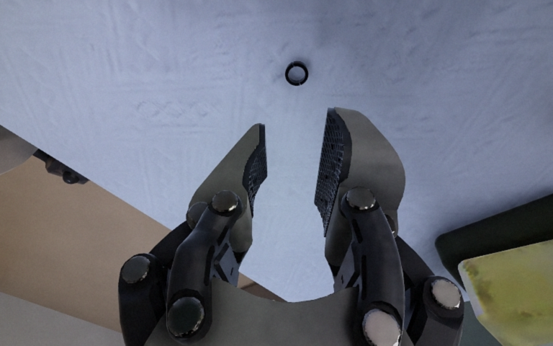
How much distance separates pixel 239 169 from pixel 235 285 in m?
0.042

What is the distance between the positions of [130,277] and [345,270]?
63 mm

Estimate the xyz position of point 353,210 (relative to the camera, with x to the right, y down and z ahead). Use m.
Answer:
(0.022, 0.011, 0.078)

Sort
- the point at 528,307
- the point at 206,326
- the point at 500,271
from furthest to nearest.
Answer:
the point at 500,271, the point at 528,307, the point at 206,326

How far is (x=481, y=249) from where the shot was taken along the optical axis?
210 millimetres

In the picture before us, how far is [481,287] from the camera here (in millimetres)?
185

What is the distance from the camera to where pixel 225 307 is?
0.068m

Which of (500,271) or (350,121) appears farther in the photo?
(500,271)

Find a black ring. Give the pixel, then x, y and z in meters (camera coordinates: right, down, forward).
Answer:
(290, 65), at (0.008, -0.060, 0.155)

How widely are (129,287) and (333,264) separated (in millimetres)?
72

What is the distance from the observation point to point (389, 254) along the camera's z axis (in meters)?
0.067

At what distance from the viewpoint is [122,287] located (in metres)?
0.079

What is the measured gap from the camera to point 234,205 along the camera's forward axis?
0.275ft

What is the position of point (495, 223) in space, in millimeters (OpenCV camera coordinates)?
(169, 39, 213)

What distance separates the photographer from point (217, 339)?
64mm

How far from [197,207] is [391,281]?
0.201 feet

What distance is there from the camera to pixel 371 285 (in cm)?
6.4

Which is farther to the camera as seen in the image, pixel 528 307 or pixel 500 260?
pixel 500 260
